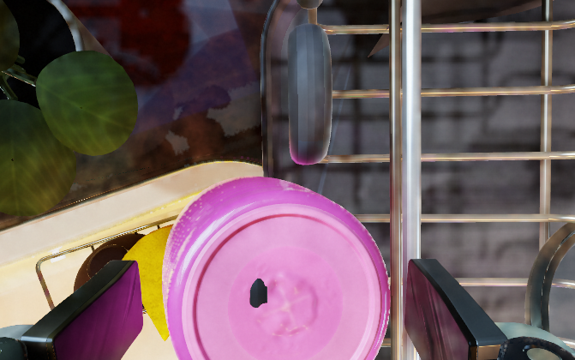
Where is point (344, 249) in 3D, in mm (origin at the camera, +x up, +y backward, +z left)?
(-18, -98, -15)

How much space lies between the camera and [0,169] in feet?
0.527

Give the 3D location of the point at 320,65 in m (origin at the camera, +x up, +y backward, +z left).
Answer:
(0.027, -0.090, -0.008)

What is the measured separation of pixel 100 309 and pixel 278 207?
0.150 feet

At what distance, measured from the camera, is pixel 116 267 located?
0.098 metres

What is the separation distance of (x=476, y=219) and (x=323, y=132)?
0.406ft

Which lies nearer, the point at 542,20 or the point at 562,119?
the point at 542,20

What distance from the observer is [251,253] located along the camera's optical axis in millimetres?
93

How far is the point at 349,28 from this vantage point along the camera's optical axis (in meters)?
0.179

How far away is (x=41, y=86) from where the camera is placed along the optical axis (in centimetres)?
13.8

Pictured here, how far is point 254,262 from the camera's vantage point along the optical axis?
93 mm

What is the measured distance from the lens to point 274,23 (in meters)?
0.207

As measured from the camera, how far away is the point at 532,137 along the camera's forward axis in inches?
8.61

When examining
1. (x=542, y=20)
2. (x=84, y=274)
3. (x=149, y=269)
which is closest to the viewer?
(x=542, y=20)

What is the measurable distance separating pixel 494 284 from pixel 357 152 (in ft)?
0.317

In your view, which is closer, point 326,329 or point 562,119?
point 326,329

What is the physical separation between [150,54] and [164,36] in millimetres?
14
